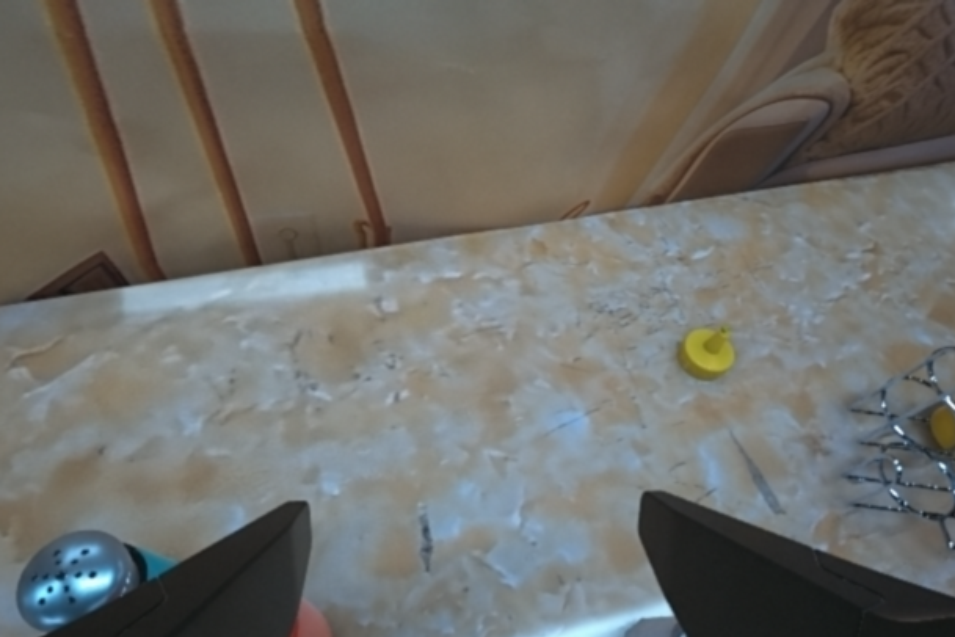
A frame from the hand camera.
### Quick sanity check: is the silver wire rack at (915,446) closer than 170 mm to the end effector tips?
No

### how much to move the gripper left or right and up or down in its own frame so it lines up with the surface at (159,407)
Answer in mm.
Left: 176 mm, then down: 46 mm

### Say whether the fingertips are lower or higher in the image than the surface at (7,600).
Higher

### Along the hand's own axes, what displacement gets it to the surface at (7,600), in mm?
Left: 227 mm, then down: 123 mm, then forward: 159 mm

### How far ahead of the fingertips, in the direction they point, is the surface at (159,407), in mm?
237 mm

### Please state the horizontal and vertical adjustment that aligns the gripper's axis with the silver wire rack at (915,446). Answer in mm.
Right: 311 mm, then down: 77 mm

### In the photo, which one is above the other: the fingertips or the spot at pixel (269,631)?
The fingertips

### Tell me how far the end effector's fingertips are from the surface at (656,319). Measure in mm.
348 mm

